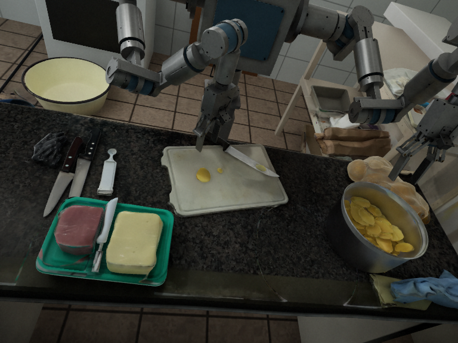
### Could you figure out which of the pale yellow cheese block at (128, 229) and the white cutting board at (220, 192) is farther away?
white cutting board

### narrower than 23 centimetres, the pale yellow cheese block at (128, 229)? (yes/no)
Yes.

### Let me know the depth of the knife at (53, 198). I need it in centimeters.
73.0

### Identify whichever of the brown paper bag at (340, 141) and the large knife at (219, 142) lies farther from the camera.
brown paper bag

